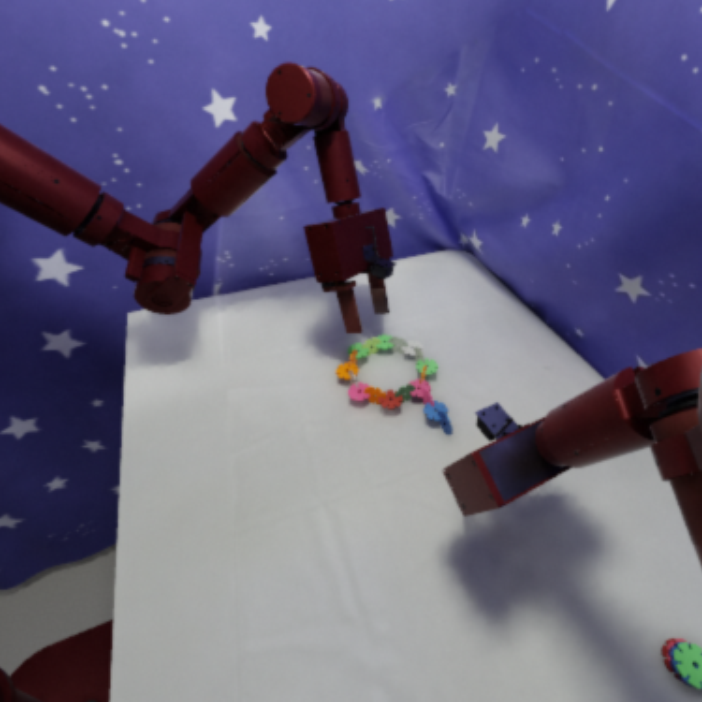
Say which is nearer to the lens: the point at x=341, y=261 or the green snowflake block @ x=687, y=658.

The green snowflake block @ x=687, y=658

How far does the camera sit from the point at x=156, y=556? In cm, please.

49.9 centimetres

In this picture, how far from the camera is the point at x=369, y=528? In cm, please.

50.0 centimetres

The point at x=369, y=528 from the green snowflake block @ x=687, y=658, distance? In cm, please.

30.6 centimetres

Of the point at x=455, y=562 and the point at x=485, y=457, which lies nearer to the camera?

The point at x=485, y=457

